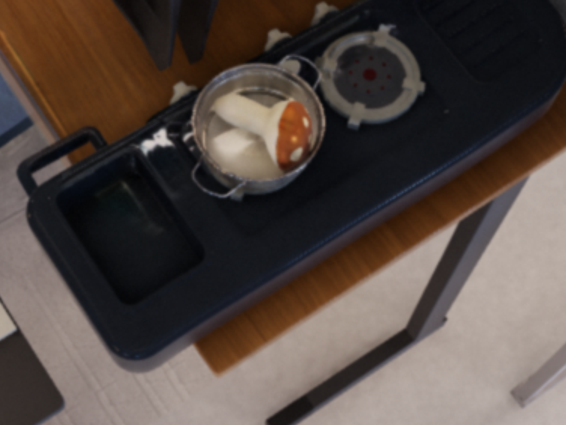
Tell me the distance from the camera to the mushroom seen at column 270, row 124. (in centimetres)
79.4 centimeters
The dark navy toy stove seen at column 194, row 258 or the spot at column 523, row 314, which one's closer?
the dark navy toy stove seen at column 194, row 258
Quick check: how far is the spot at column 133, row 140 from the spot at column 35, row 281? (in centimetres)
76.6 centimeters
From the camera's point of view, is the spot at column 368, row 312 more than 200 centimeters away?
no
